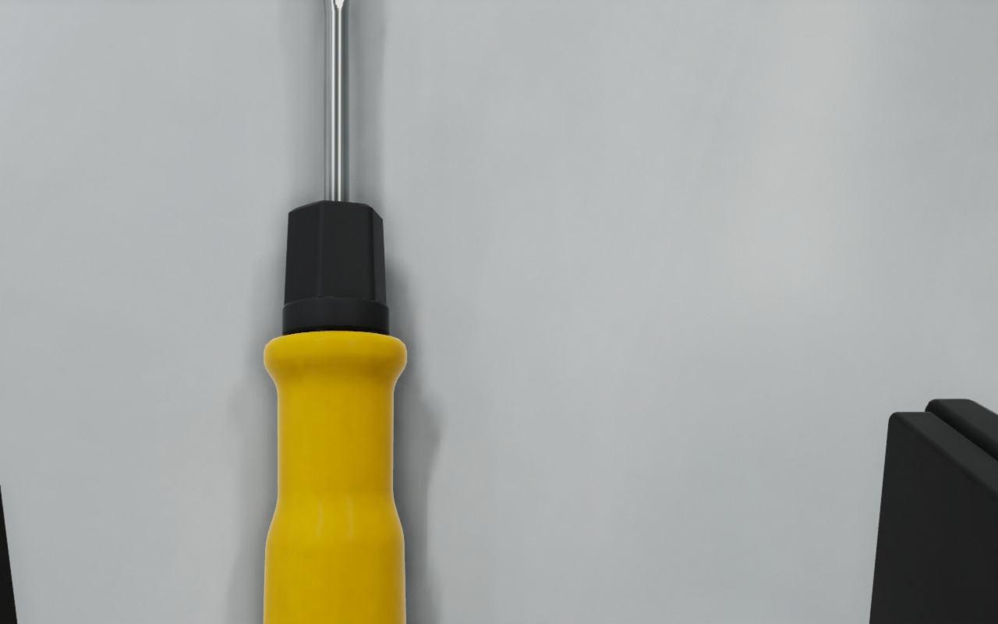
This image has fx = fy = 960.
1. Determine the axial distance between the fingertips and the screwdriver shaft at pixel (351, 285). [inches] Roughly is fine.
Approximately 2 inches.
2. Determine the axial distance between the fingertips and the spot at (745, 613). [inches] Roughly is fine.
Approximately 2 inches.
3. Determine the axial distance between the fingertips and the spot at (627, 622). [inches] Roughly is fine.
Approximately 2 inches.
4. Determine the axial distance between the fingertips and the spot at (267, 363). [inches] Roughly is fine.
Approximately 2 inches.
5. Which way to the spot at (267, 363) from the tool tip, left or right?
Left.
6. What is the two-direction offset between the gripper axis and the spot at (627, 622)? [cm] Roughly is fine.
Right by 2 centimeters; down by 4 centimeters.
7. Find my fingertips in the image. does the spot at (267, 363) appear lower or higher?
Higher.
